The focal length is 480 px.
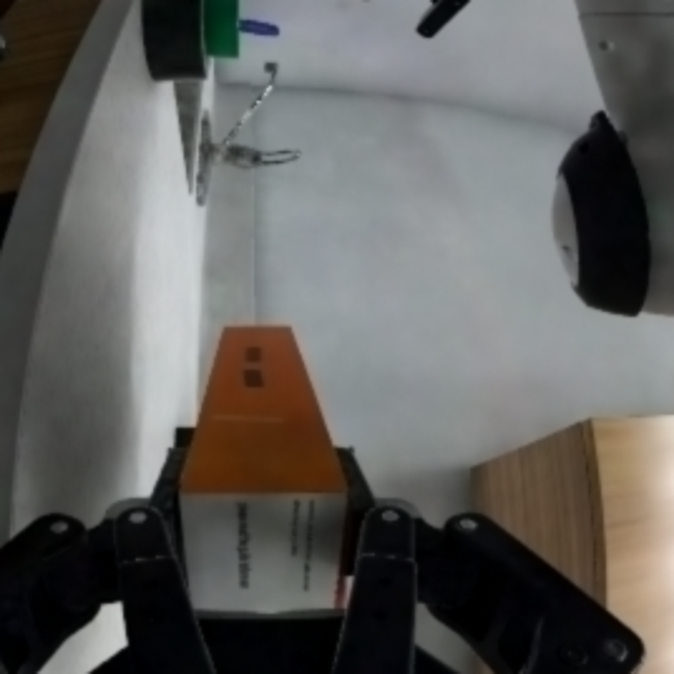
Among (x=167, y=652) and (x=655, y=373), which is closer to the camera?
(x=167, y=652)

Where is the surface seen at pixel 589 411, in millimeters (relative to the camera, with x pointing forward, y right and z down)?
(938, 560, 143)

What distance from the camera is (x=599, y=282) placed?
0.23m

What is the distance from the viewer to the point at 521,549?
3.71 inches

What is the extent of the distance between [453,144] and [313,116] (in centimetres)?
37.9

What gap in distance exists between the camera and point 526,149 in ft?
4.14

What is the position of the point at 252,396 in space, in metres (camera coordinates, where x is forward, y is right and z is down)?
(0.172, -0.031, 0.022)

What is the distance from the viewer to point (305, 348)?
875mm

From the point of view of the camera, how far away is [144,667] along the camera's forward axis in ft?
0.17

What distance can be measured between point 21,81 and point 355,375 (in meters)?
0.71

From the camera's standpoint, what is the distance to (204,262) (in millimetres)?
899

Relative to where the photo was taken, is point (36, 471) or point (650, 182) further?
point (650, 182)

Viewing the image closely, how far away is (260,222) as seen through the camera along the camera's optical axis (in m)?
0.98

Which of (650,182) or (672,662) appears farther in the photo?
(672,662)

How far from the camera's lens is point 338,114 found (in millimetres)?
1174

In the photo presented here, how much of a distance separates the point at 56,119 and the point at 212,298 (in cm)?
66.1

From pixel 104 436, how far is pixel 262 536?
0.19 m
